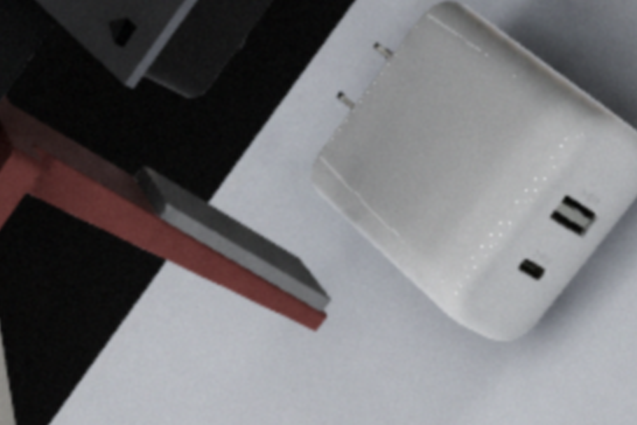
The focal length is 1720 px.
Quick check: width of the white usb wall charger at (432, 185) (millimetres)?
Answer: 54mm.
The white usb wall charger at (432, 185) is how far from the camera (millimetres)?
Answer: 323mm.
